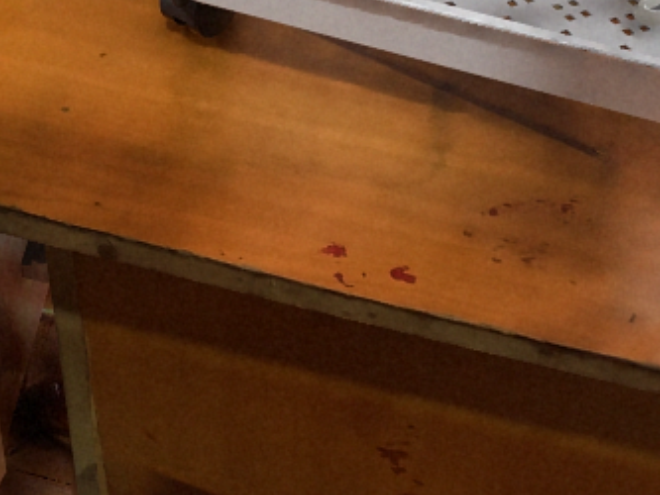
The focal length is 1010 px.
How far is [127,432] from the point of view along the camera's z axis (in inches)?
23.90

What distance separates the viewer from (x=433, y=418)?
51.9cm

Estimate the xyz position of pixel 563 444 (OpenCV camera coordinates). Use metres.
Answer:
(0.115, 0.097, 0.508)

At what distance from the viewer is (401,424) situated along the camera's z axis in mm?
529

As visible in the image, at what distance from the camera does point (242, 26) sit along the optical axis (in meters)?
0.52

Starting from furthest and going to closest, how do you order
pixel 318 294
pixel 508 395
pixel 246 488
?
pixel 246 488 > pixel 508 395 > pixel 318 294

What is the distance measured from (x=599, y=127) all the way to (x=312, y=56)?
0.481 ft

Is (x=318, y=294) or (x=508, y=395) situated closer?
(x=318, y=294)

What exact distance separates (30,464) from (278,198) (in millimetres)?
693

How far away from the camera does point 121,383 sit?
1.858 ft

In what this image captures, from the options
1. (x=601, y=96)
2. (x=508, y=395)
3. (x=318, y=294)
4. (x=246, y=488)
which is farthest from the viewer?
(x=246, y=488)

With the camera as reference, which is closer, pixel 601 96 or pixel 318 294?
pixel 318 294

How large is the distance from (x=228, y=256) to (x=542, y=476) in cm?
22.5

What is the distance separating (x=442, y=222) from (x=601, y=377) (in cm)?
9.1

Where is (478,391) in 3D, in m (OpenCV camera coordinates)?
(0.071, 0.069, 0.492)

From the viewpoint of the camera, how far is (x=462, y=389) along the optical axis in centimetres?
49.4

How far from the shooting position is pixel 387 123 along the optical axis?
1.576ft

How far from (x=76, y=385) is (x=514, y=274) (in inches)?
11.09

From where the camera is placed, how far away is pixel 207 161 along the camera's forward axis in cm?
44.9

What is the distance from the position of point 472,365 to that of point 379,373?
4.8cm

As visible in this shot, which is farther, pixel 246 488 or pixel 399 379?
pixel 246 488

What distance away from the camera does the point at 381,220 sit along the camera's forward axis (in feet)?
1.43

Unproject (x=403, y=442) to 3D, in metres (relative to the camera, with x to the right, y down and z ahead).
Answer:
(0.038, 0.103, 0.541)
